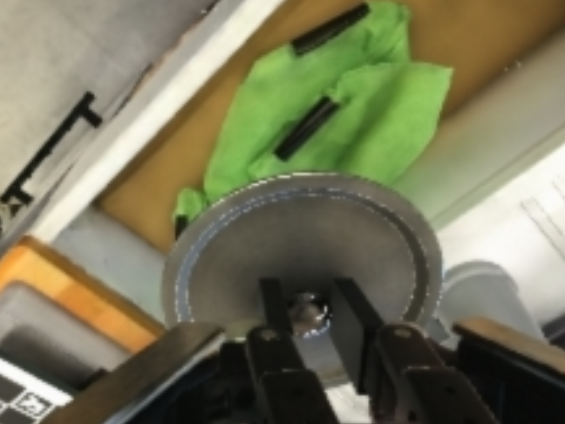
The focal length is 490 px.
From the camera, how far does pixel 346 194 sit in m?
0.156

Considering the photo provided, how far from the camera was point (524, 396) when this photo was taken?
4.74 inches

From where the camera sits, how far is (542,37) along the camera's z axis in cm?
34.0

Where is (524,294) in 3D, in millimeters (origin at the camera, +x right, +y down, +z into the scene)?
(143, 51, 311)

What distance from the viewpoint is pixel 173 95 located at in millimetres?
245

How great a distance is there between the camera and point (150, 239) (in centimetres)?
36.4

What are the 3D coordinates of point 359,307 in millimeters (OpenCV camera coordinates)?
(21, 28, 146)

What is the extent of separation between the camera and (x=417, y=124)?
0.954 feet

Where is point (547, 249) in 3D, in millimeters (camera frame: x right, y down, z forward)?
(148, 23, 296)

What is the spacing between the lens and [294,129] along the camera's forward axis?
311 millimetres

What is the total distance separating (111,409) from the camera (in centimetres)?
8.4

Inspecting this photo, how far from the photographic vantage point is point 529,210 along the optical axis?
11.15 inches
